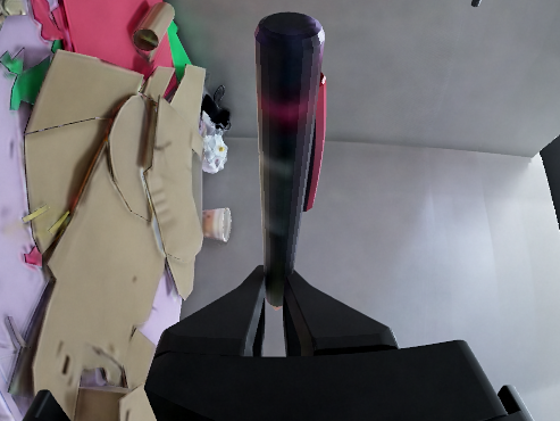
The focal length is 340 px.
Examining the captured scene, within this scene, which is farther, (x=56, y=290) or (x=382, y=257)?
(x=382, y=257)

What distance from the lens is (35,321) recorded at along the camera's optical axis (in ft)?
0.726

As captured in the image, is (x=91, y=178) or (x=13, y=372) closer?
(x=13, y=372)

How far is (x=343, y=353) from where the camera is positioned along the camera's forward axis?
65mm

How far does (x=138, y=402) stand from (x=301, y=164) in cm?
31.3

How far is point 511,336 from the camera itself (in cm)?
62.2

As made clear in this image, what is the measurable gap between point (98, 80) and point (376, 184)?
2.134 ft

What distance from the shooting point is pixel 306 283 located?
0.110 metres

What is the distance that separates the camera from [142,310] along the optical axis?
429 mm

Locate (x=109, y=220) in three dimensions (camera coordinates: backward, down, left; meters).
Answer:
(-0.339, 0.013, 0.188)

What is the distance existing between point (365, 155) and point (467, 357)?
2.541 feet

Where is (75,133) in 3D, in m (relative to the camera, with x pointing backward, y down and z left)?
(-0.270, -0.070, 0.193)

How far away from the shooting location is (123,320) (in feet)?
1.213

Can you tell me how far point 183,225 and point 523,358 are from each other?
0.808m

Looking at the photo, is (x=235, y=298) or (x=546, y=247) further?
(x=546, y=247)

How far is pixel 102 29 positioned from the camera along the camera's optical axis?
0.283m

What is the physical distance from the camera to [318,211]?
2.479 feet
